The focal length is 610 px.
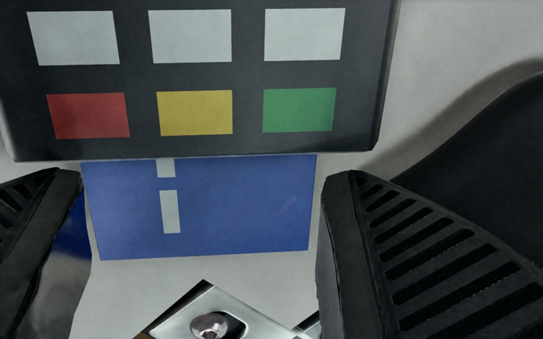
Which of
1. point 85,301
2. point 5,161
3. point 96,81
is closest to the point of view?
point 96,81

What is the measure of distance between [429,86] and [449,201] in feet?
0.095

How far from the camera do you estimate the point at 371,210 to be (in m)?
0.113

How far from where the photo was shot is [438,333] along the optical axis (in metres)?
0.083

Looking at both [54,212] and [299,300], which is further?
[299,300]

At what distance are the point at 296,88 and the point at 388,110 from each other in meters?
0.045

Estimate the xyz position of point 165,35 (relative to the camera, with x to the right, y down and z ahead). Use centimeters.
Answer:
(-1.9, -2.3, 10.6)

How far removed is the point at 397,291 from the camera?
0.089m

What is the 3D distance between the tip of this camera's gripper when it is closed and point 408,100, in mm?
60

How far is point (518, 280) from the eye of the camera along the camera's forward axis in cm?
9.3

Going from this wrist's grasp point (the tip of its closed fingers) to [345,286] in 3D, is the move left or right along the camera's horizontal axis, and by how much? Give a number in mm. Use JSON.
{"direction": "right", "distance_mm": 24}

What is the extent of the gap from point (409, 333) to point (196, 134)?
0.058 m

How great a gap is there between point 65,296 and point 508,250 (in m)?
0.076

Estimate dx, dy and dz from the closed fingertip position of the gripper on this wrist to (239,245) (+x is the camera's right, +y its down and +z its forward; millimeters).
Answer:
(5, 10, 29)

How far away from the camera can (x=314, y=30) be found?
0.354 ft

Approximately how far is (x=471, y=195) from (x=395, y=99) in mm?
30

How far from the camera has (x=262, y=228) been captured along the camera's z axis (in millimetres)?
154

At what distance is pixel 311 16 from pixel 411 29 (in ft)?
0.137

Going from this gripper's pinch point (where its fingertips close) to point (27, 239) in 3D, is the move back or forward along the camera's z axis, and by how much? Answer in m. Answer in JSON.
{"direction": "back", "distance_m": 0.028}

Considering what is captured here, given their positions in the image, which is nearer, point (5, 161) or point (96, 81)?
point (96, 81)

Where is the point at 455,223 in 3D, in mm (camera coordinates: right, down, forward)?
(32, 10, 107)

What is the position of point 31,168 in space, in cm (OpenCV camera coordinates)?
(-6.1, 0.0, 15.3)

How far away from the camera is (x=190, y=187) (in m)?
0.143

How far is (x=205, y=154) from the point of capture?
0.403ft

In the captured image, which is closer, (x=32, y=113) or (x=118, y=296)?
(x=32, y=113)

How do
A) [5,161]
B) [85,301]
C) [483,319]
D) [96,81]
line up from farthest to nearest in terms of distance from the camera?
[85,301] → [5,161] → [96,81] → [483,319]

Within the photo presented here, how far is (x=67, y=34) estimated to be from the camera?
0.342 ft
